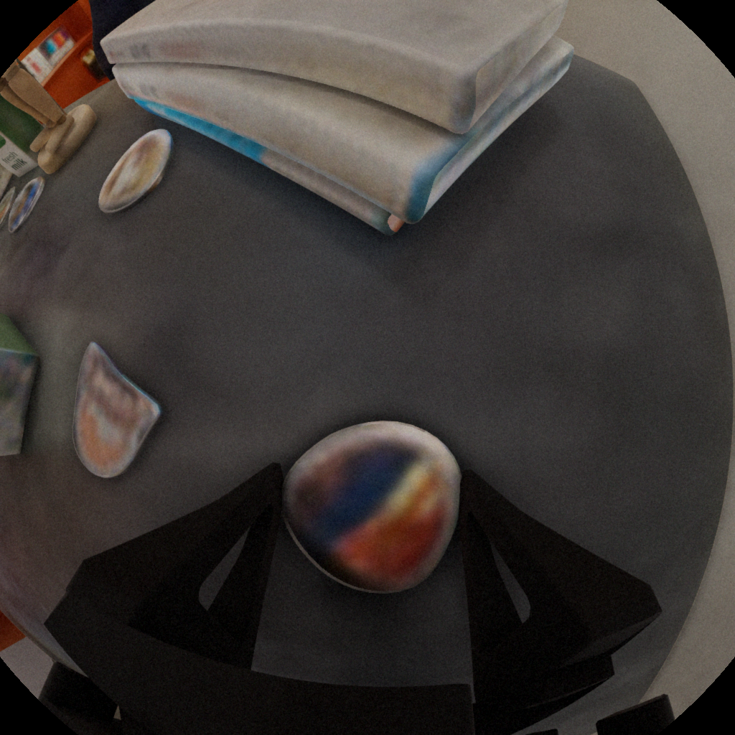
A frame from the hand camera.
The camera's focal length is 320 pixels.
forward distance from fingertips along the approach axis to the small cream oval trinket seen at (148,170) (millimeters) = 83
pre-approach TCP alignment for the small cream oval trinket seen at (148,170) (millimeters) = left 135 / up 131
